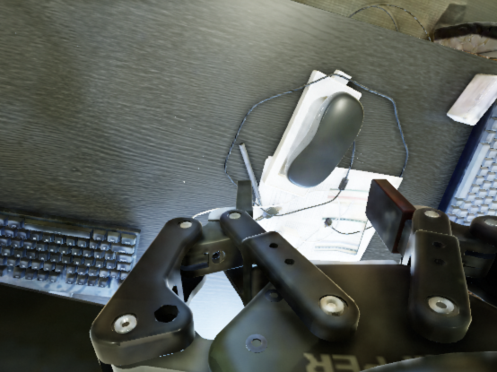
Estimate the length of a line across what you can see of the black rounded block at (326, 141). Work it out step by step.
Physical size ≈ 7.3 cm
Opposite edges: (308, 130), (345, 153)
Size in the image = √((345 - 308)² + (153 - 130)²) = 44 px
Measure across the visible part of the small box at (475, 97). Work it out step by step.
Physical size ≈ 5.3 cm
Opposite edges: (464, 89), (488, 107)
Size in the image = √((488 - 464)² + (107 - 89)²) = 30 px
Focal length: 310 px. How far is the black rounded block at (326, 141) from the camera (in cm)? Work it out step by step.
Distance = focal length × physical size / size in the image = 310 × 7.3 / 44 = 51.4 cm
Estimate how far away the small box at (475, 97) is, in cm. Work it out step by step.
Distance = focal length × physical size / size in the image = 310 × 5.3 / 30 = 54.8 cm
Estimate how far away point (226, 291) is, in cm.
71.7
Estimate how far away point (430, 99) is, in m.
0.57
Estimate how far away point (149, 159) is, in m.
0.54
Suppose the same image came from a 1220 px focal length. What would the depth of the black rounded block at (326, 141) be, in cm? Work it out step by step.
Distance = focal length × physical size / size in the image = 1220 × 7.3 / 44 = 202.4 cm
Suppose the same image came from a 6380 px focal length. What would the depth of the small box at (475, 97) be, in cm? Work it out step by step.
Distance = focal length × physical size / size in the image = 6380 × 5.3 / 30 = 1127.1 cm
